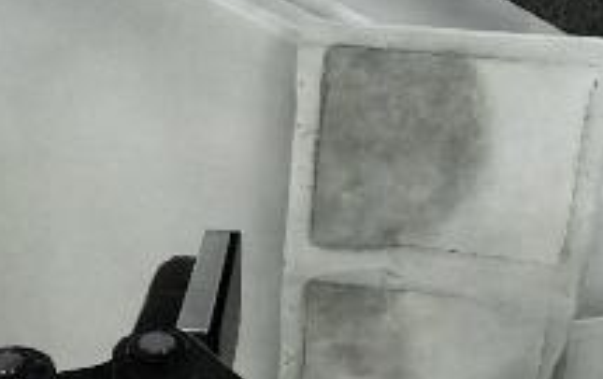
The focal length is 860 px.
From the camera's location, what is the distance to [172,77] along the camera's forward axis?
21.2 cm

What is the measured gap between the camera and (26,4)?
206 mm

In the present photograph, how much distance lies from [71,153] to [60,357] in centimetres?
6.1

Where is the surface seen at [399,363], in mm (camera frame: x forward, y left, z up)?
(231, -26, -47)

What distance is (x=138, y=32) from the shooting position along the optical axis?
20.8 cm

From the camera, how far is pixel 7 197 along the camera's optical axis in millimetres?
224

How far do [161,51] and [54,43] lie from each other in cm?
2.5

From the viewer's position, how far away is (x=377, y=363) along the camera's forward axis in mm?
231

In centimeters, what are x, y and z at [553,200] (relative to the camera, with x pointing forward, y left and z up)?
(21.2, -6.2, -0.3)

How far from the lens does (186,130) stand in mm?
217

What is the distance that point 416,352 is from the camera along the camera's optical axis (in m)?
0.230

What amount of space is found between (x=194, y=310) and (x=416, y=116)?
0.098 m

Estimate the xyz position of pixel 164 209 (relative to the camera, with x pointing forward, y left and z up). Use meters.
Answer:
(0.224, 0.036, -0.005)

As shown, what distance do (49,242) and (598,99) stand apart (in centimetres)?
14.3

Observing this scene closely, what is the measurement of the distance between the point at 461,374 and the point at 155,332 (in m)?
0.136

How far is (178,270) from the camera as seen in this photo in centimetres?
14.5

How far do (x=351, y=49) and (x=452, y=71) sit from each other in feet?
0.080

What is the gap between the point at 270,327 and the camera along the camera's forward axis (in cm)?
23.7
